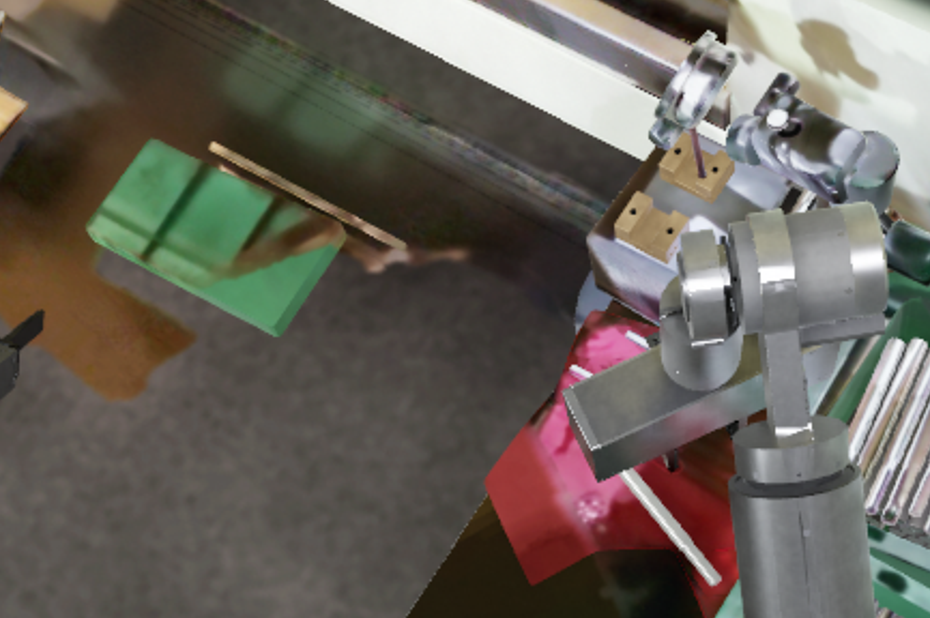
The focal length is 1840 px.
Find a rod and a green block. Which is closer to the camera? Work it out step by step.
Rod: at (656, 507), depth: about 139.0 cm
Green block: at (211, 247), depth: about 214.3 cm
Comparison: 139.0 < 214.3
Closer to the camera: rod
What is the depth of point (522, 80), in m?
1.573
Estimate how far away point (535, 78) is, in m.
1.553
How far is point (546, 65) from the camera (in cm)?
151.7
